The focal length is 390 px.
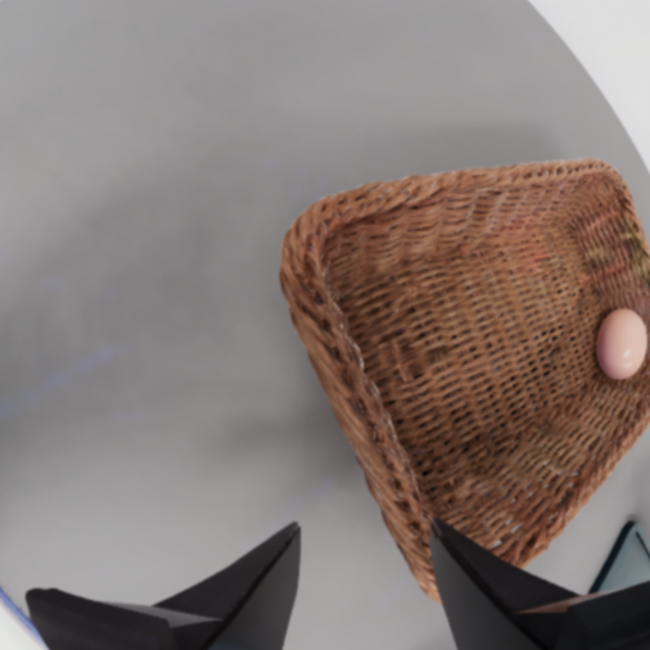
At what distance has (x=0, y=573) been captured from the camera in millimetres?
127

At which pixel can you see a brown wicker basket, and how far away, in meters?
(445,228), 0.193 meters

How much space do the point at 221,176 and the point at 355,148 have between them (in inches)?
3.38

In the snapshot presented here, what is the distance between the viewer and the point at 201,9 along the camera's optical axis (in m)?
0.215

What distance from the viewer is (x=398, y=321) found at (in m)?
0.204

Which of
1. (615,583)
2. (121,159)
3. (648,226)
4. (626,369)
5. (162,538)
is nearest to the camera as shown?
(162,538)

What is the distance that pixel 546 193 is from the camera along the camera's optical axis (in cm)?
21.3

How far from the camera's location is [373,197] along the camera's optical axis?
0.152m

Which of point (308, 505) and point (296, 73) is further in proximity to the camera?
point (296, 73)

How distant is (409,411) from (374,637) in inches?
5.76

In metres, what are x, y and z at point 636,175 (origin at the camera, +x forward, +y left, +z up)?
(0.361, -0.393, 0.214)

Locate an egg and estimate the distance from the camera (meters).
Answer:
(621, 360), 0.221 meters

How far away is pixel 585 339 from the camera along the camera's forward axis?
9.94 inches

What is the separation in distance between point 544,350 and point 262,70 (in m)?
0.271

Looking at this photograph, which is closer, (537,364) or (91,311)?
(91,311)

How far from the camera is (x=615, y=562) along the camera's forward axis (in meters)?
0.238

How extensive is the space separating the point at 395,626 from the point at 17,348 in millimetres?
267

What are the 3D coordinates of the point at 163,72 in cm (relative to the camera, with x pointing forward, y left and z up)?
(20.0, 10.9, 16.4)

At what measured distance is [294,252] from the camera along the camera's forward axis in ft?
0.449
